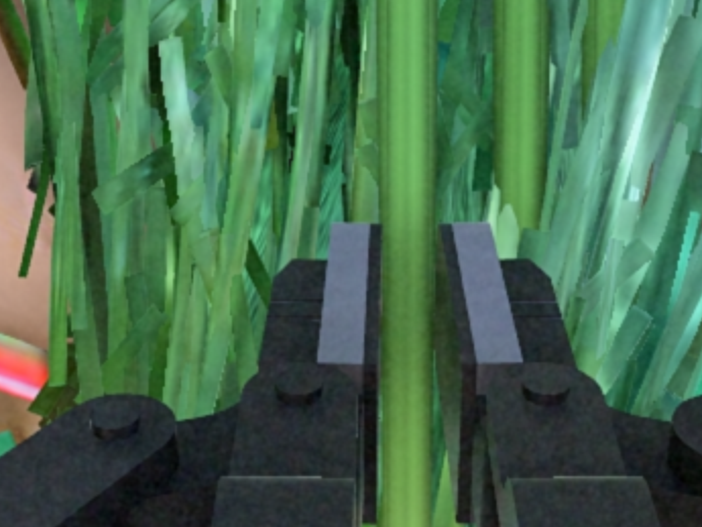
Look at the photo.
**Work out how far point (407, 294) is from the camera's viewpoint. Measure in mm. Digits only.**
188

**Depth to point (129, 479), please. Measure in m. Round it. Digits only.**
0.13

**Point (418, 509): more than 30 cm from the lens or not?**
No

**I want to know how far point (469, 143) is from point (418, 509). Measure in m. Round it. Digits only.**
0.05

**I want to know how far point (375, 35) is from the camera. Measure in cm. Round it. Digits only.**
20

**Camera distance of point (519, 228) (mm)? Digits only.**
203

